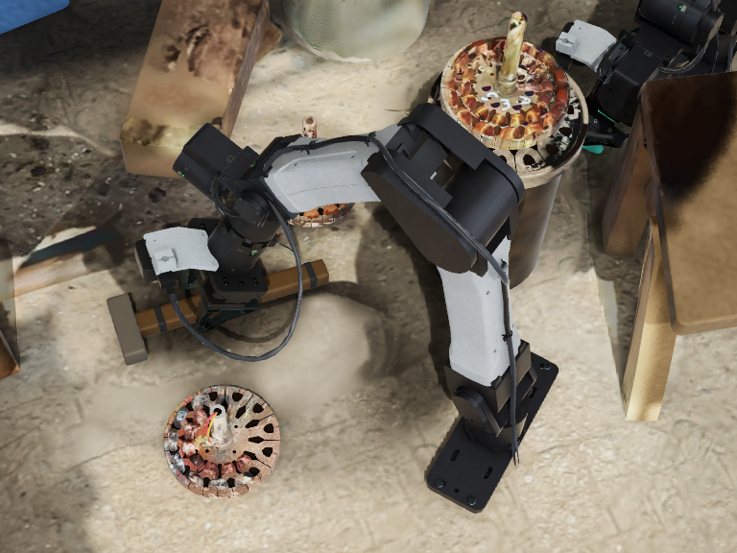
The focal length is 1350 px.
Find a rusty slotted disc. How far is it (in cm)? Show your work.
Position in the image: (224, 449)
Opposite edges: (163, 442), (279, 442)
Span in the image = 279 - 163 = 116 px
Actual span: about 12.7 cm
Depth = focal length * actual span / span in the image = 1350 * 12.7 / 116 = 147.8 cm
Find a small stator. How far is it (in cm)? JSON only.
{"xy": [528, 102], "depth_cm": 137.9}
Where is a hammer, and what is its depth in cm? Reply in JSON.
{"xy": [133, 345], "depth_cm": 152.2}
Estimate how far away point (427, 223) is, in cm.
115.7
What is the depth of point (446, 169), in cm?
143.3
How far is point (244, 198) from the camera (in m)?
1.335
